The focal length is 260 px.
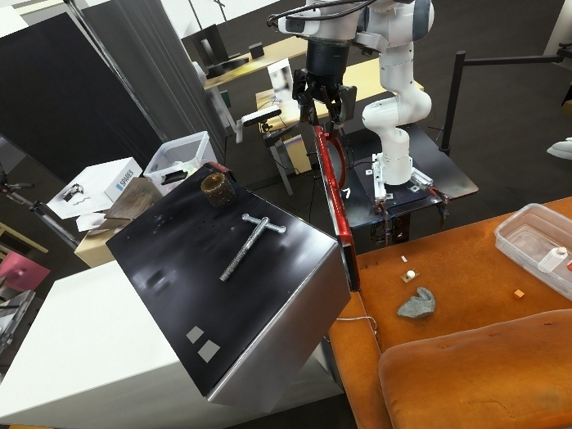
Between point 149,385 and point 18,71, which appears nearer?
point 149,385

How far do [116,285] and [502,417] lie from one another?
3.929 ft

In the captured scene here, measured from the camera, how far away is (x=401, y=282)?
1270 millimetres

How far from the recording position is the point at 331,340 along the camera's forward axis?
1087 millimetres

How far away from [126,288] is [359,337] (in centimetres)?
90.6

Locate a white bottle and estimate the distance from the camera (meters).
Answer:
[551, 261], 1.036 meters

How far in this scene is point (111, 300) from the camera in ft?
3.02

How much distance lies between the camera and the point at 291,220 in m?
0.52

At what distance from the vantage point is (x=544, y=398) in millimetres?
586

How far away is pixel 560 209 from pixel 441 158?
0.65 metres

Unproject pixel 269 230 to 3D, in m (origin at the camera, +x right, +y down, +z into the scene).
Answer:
(-0.031, 0.032, 0.525)

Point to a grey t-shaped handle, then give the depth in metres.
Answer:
(254,237), 0.510 metres

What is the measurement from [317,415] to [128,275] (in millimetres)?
1356

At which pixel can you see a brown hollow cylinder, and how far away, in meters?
(222, 187), 0.569 meters

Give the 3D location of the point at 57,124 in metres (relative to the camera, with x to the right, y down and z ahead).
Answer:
(-1.444, -0.574, 1.723)

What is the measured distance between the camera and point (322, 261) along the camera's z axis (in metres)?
0.45

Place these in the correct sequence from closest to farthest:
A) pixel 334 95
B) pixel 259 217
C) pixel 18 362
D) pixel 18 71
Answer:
pixel 334 95, pixel 259 217, pixel 18 362, pixel 18 71

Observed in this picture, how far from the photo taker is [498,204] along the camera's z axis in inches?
73.21

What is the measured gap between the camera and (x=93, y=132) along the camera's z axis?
179.9 cm

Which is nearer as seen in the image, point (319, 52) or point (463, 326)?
point (319, 52)
